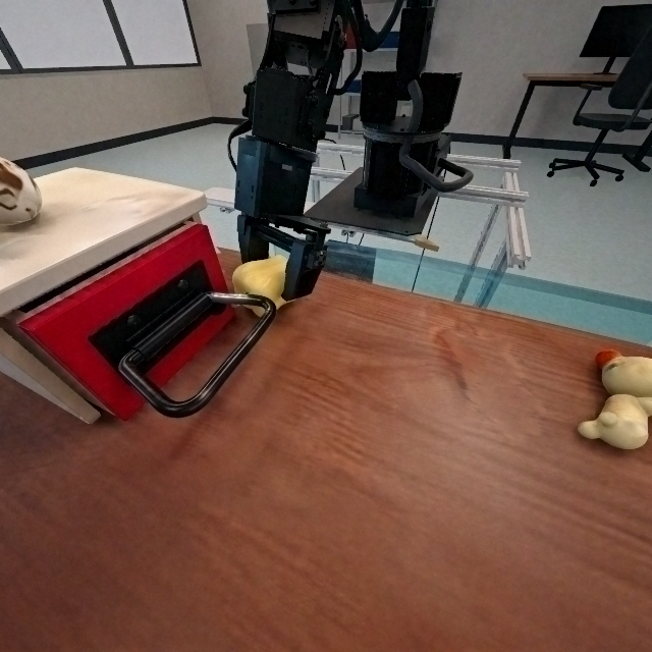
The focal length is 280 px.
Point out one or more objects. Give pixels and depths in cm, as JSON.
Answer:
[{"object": "pale yellow toy", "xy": [632, 373], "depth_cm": 17.7}, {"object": "drawer", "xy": [150, 333], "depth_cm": 17.2}]

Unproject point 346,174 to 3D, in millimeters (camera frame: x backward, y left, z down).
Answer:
(-544, -41, -297)

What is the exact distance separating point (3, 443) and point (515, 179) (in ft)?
2.643

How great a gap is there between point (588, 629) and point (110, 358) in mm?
258

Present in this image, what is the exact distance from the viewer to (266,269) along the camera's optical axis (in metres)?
0.236

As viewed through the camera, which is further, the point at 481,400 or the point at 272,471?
the point at 481,400

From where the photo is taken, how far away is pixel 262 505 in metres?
0.147

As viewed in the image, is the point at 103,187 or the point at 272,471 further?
the point at 103,187

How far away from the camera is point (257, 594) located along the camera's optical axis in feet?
0.404

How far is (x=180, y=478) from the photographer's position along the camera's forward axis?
0.157m

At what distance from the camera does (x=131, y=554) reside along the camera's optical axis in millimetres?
133

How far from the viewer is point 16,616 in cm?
11.9

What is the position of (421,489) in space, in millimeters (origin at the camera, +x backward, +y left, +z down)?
(-152, -52, 90)

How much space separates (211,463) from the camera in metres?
0.163

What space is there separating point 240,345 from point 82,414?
103 millimetres

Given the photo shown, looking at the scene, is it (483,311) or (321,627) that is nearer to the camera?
(321,627)

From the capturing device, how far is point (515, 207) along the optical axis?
1.587 feet

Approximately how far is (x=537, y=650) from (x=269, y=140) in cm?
28.5
